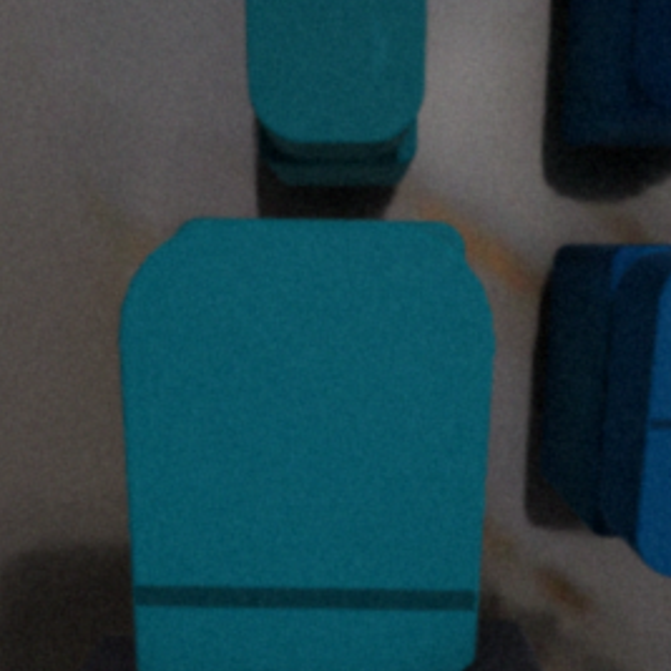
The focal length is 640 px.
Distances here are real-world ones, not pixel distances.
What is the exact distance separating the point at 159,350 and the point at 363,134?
0.233ft

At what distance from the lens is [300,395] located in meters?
0.050

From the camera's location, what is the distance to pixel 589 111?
0.144m

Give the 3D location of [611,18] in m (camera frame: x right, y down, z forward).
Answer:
(0.056, -0.063, 0.133)

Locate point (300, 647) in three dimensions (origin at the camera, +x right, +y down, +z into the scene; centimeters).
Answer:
(-0.3, 2.7, 5.3)

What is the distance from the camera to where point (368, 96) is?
109mm

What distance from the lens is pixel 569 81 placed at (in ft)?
0.516

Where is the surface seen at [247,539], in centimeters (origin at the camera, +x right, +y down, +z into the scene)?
(-0.7, 1.7, 5.2)

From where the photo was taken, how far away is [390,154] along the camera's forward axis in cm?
12.8

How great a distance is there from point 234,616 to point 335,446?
0.017m

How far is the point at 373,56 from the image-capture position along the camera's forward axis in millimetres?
108

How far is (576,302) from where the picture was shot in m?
0.149

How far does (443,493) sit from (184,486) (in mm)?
21

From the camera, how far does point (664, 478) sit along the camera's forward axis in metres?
0.115

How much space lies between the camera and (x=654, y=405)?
11.4cm
